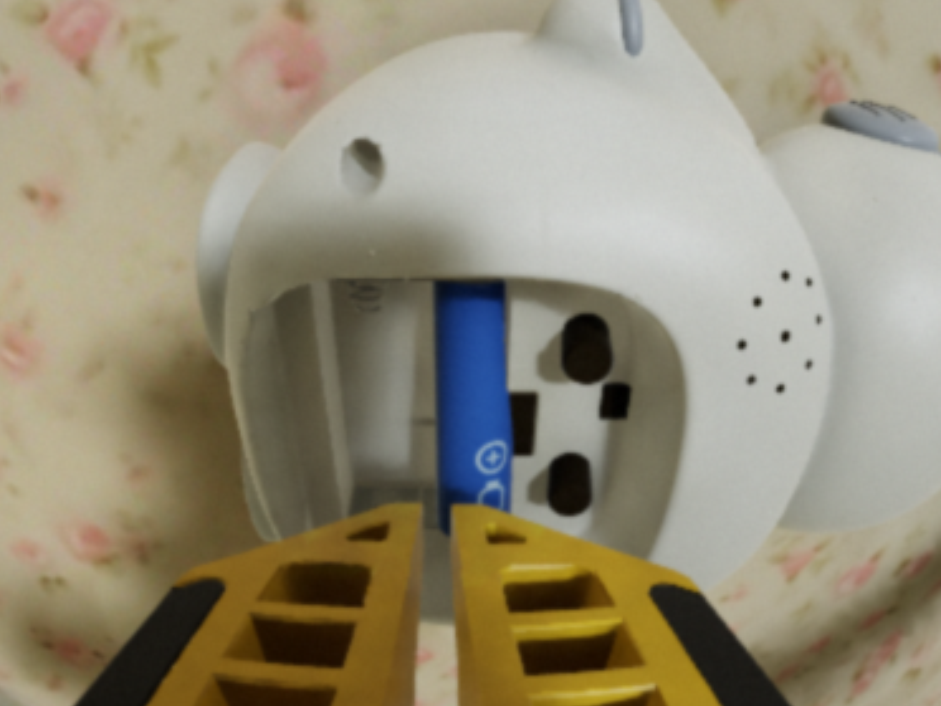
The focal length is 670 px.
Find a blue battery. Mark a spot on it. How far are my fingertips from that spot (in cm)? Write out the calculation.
Where the fingertips would meet: at (434, 528), depth: about 9.5 cm
Blue battery: at (469, 393), depth: about 10.7 cm
Forward = object depth - fingertip depth = 10.7 - 9.5 = 1.2 cm
Right of the fingertips: about 0.6 cm
Down from the fingertips: about -1.9 cm
Straight-line distance = sqrt(forward^2 + right^2 + down^2) = sqrt(1.2^2 + 0.6^2 + (-1.9)^2) = 2.3 cm
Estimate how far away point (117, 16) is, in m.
0.140
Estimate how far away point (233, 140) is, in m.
0.157
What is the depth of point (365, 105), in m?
0.095
